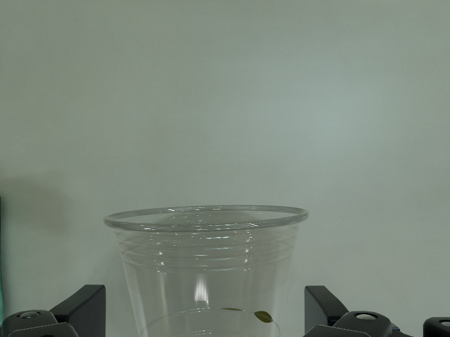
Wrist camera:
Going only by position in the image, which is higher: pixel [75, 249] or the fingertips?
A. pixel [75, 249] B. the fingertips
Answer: A
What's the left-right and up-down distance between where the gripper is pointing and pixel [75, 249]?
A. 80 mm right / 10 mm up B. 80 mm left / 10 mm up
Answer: B
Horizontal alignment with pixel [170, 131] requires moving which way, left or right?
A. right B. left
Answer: B
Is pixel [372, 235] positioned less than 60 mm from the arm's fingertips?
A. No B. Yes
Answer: A
